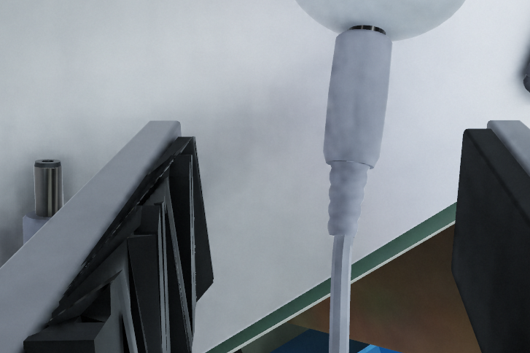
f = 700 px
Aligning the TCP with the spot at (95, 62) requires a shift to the left.
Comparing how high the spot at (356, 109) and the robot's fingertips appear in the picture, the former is higher.
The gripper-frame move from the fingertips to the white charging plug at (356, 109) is 1 centimetre right, 0 centimetres up and 4 centimetres forward.
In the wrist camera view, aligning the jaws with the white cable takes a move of 0 centimetres right and 3 centimetres down.
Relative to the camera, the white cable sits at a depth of 12 centimetres.
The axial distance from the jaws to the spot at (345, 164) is 4 centimetres.
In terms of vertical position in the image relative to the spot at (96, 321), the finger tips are further up.
